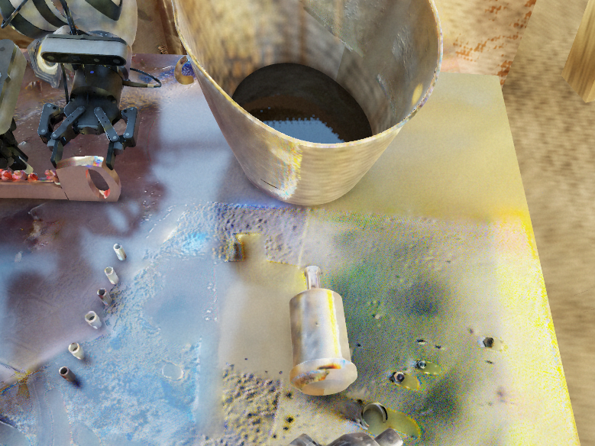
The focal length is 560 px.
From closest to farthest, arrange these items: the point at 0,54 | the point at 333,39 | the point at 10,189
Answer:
the point at 0,54 → the point at 10,189 → the point at 333,39

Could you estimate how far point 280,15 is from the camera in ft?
3.142

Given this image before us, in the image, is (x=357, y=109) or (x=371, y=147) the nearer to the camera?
(x=371, y=147)

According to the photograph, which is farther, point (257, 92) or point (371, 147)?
point (257, 92)

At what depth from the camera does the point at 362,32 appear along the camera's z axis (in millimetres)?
904

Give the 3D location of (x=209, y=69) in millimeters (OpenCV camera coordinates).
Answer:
(-139, -244, 890)

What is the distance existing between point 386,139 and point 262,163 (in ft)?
0.602

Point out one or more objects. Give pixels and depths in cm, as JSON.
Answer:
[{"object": "fuel filter", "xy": [327, 357], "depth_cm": 70.1}]

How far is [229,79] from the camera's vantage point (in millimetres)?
953

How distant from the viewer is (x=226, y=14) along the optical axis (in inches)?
36.09

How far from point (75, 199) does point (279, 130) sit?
0.348 m

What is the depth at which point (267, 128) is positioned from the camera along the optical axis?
0.644m

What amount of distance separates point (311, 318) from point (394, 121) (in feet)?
1.057

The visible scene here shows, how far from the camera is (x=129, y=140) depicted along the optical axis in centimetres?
85.5

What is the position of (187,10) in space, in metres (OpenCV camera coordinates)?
(-0.162, -0.313, 0.827)

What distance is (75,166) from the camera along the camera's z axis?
2.689 ft

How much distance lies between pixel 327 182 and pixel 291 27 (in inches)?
13.14

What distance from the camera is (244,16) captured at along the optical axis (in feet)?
3.077
